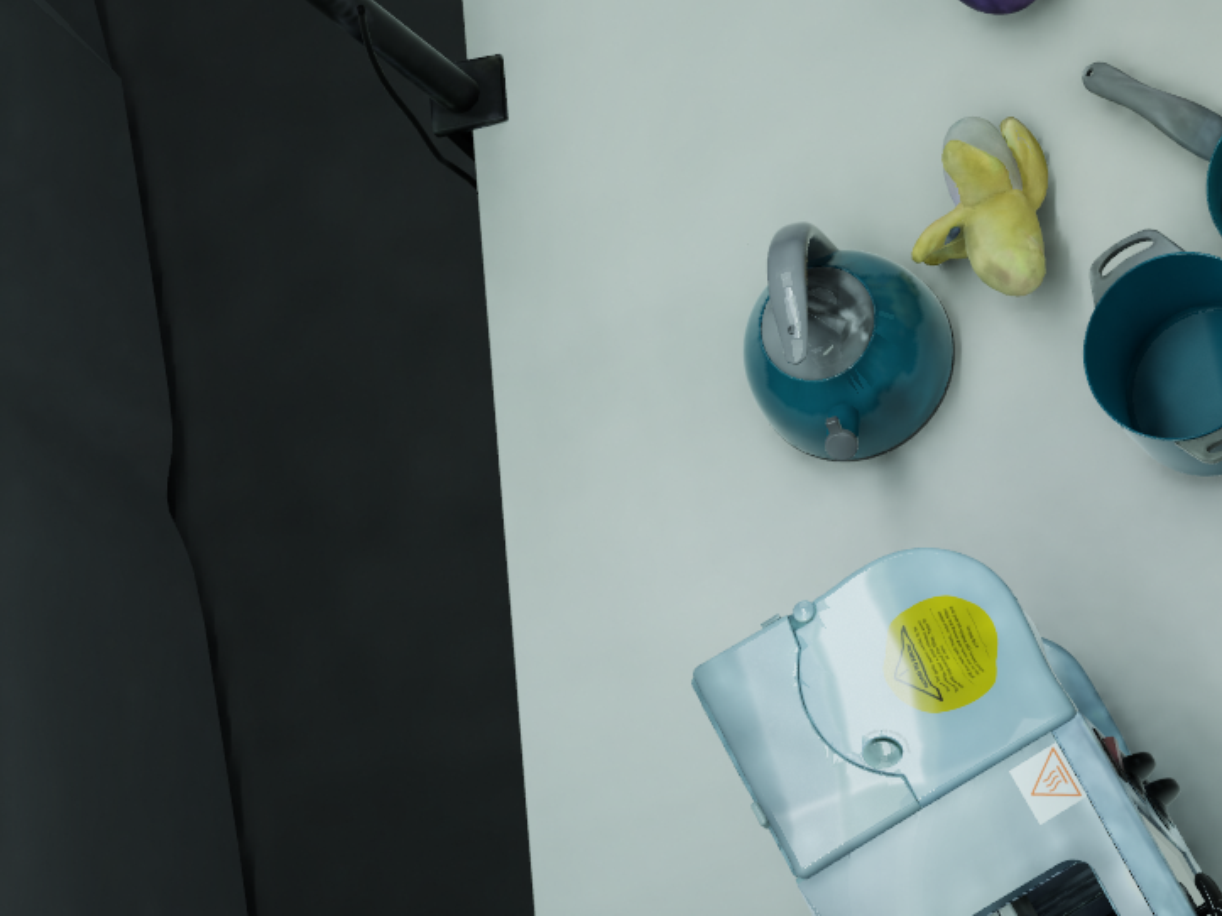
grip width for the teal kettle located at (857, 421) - 12 cm
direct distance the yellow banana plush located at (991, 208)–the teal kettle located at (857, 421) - 15 cm
